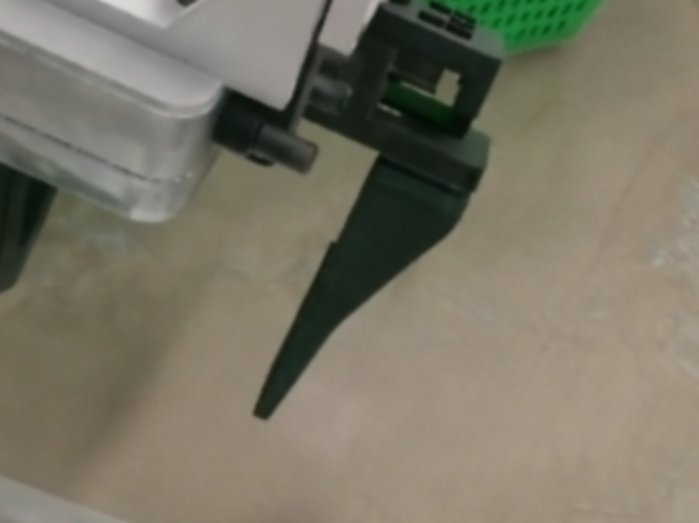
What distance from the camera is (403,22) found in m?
0.239

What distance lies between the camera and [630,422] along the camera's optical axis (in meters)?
0.423

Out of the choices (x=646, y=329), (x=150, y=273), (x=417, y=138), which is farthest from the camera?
(x=646, y=329)

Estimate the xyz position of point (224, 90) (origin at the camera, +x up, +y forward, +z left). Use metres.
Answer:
(0.026, 0.191, 0.019)

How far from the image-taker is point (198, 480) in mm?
375

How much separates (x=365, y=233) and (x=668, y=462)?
205 mm

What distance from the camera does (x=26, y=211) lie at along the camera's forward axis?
0.297m

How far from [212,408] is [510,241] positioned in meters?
0.138

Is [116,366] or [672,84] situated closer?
[116,366]

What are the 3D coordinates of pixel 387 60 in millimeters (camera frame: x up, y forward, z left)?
(39, 239, -7)

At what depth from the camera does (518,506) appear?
1.289ft

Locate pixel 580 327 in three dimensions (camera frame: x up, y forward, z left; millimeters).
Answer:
(-23, 446, -83)

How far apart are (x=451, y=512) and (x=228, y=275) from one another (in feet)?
0.363

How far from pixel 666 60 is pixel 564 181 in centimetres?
10.5

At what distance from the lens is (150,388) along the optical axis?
1.285ft

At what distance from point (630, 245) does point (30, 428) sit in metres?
0.234

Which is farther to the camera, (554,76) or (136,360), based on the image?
(554,76)

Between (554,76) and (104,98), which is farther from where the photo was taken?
(554,76)

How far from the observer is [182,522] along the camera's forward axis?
0.365m

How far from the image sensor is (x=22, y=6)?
18.7cm

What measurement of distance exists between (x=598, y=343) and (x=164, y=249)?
0.511ft

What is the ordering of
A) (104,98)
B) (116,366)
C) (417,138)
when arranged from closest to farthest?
(104,98), (417,138), (116,366)

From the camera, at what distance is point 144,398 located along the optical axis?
1.276ft
